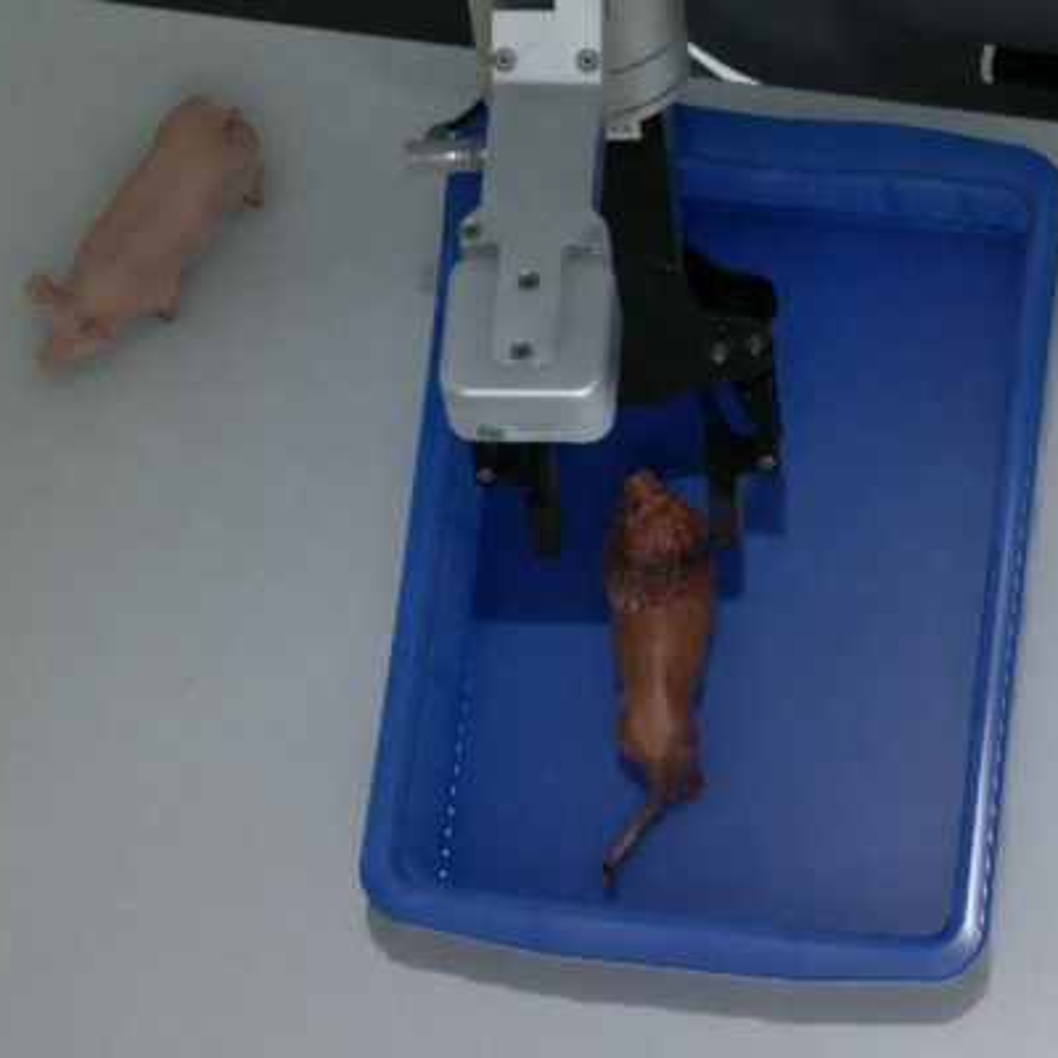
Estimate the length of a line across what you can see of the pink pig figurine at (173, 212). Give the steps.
Physical span ≈ 9.6 cm
Opposite edges: (44, 367), (248, 124)
Apparent span = √((248 − 44)² + (367 − 124)²) = 317 px
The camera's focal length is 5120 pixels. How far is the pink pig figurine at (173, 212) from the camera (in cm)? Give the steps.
Distance = focal length × physical span / apparent span = 5120 × 9.6 / 317 = 155.1 cm
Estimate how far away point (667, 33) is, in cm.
135.2
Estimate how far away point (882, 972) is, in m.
1.437
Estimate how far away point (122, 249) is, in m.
1.530
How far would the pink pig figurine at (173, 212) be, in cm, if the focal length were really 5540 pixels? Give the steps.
Distance = focal length × physical span / apparent span = 5540 × 9.6 / 317 = 167.8 cm
